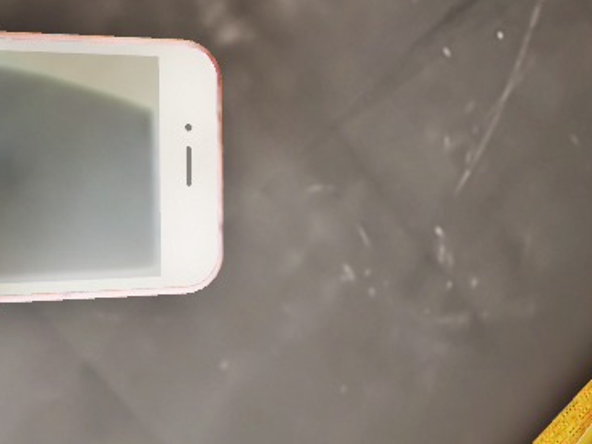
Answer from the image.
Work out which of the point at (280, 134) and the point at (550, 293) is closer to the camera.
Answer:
The point at (280, 134) and the point at (550, 293) differ in depth, and the closer of them is the point at (280, 134).
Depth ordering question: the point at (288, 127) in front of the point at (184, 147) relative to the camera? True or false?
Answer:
false
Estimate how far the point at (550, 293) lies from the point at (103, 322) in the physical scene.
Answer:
Measured in 3D, the distance from the point at (103, 322) to the point at (550, 293) is 169 mm.
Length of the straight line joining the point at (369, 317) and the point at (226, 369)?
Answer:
The point at (369, 317) and the point at (226, 369) are 54 mm apart.
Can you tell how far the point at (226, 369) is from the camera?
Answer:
As far as I can tell, the point at (226, 369) is 254 mm from the camera.
